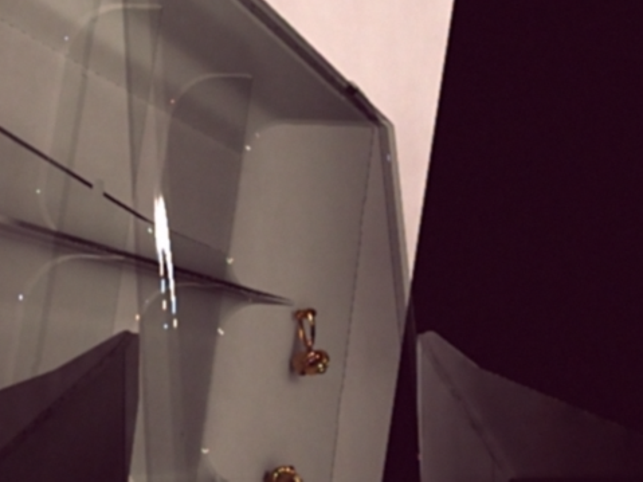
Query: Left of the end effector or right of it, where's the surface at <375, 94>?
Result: Right, no doubt.
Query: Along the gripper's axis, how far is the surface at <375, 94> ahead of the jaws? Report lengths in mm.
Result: 343 mm from the fingertips.
